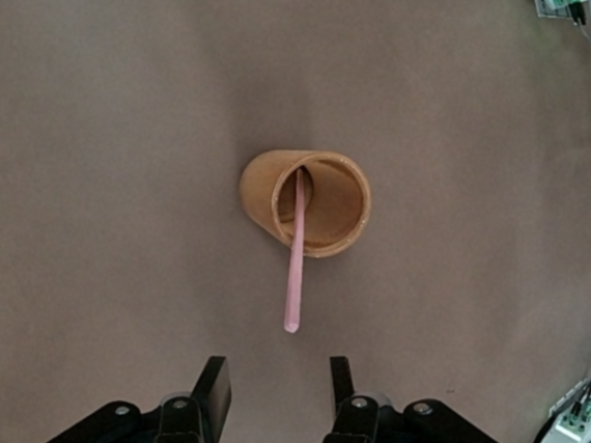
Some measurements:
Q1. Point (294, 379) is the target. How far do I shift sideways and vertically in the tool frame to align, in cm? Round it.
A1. left: 1 centimeter / down: 15 centimeters

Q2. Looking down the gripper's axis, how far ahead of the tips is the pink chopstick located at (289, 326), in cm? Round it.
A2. 6 centimeters

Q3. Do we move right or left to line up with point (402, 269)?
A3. right

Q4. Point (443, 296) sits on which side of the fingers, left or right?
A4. right

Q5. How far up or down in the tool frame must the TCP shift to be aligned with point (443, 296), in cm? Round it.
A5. down: 7 centimeters

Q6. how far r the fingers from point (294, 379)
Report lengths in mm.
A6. 335 millimeters

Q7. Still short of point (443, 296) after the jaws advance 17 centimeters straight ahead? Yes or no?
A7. yes

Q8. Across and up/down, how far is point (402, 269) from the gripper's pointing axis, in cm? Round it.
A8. right: 13 centimeters, down: 2 centimeters

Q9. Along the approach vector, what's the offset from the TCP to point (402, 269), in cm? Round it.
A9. 33 centimeters

